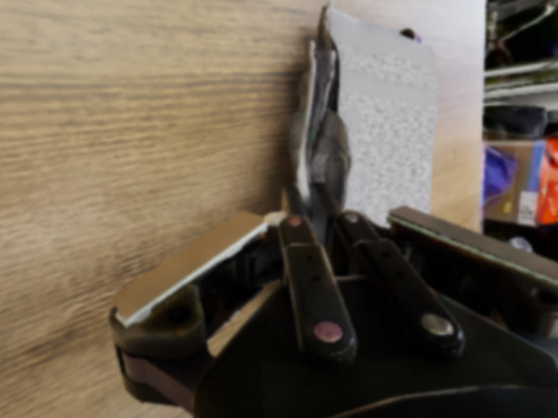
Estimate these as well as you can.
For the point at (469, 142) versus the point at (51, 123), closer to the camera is the point at (51, 123).
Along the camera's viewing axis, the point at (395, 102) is 9.9 in out.
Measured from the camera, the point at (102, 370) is 6.7 in away.
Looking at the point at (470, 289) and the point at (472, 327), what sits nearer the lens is the point at (472, 327).
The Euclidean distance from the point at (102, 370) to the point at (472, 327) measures 6.5 in.
